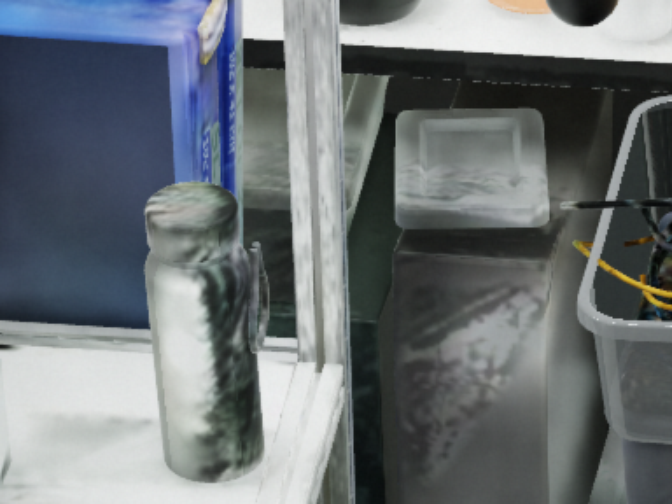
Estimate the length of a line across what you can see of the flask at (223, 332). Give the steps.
Actual span ≈ 9.2 cm
Opposite edges: (150, 332), (265, 332)
Span in pixels = 265 - 150 = 115 px
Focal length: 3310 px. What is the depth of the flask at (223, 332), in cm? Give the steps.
Depth = focal length * actual span / span in pixels = 3310 * 9.2 / 115 = 264.8 cm
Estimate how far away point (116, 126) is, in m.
2.661
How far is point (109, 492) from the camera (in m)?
2.571
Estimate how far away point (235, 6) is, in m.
2.772
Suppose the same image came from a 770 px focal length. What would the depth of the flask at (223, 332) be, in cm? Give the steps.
Depth = focal length * actual span / span in pixels = 770 * 9.2 / 115 = 61.6 cm
